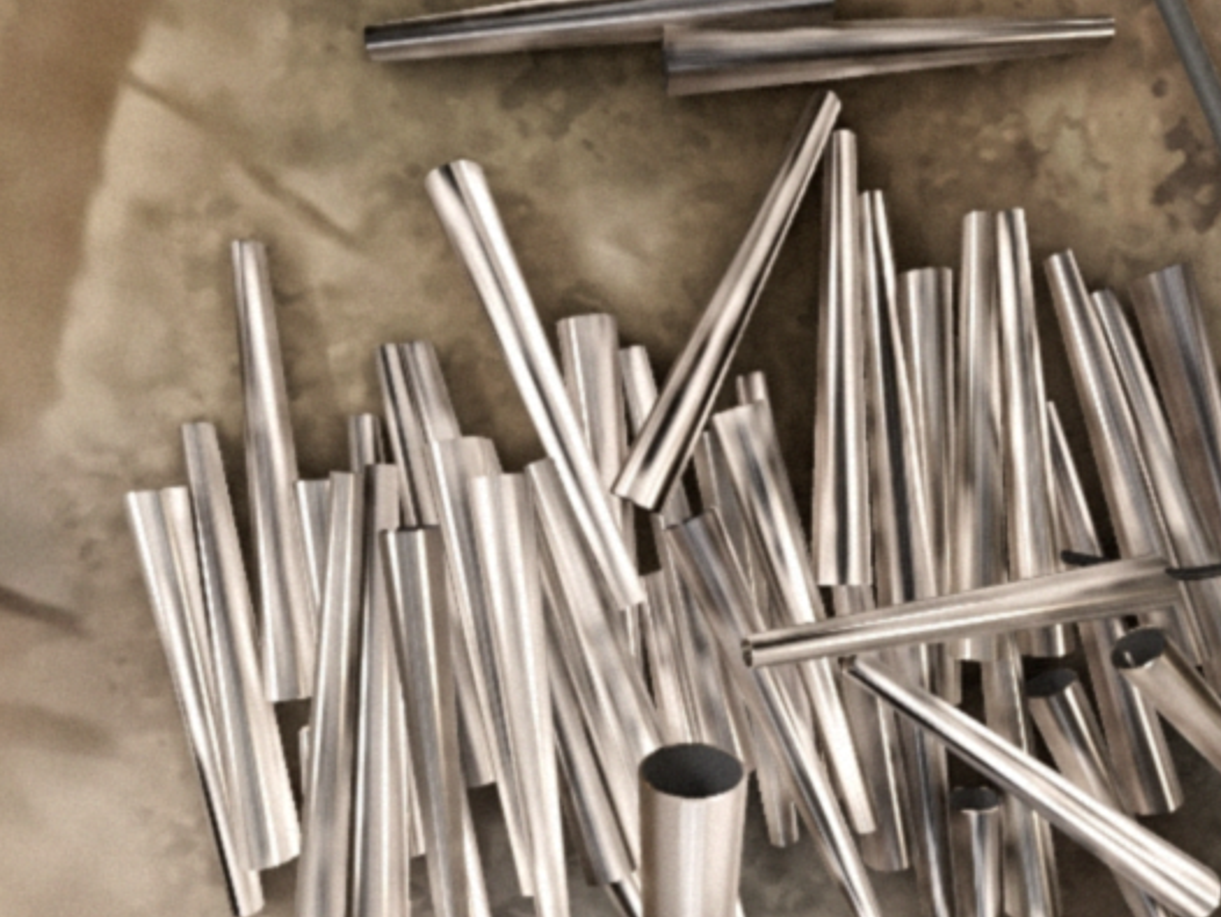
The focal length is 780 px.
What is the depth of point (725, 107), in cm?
27.8
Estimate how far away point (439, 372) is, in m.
0.275
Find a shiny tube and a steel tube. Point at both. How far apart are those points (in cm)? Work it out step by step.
Shiny tube: pixel (1171, 289), depth ≈ 27.2 cm
Steel tube: pixel (737, 47), depth ≈ 25.8 cm
Gap across the image ≈ 17.0 cm
Depth gap = 27.2 - 25.8 = 1.4 cm
Straight-line distance = sqrt(gap across the image^2 + depth gap^2) = sqrt(17.0^2 + 1.4^2) = 17.1 cm
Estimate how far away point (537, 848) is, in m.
0.257
